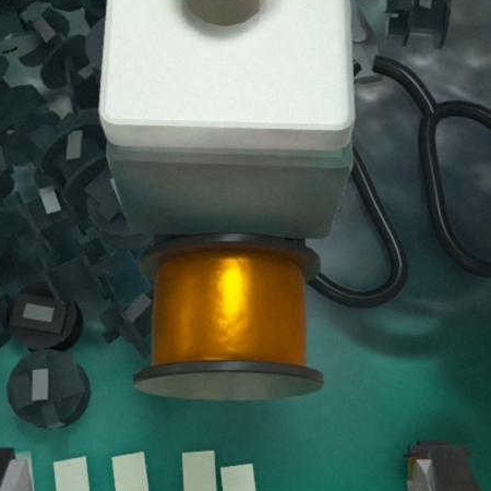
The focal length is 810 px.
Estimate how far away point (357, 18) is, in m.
0.404
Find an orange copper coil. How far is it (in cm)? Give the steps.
Pixel: (202, 349)
Edge pixels: (151, 316), (306, 316)
Size in pixels = 306 - 151 = 155 px
Real size ≈ 2.3 cm
Depth = focal length * real size / size in pixels = 810 * 2.3 / 155 = 12.0 cm
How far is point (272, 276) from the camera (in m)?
0.115
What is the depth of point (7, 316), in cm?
34.0
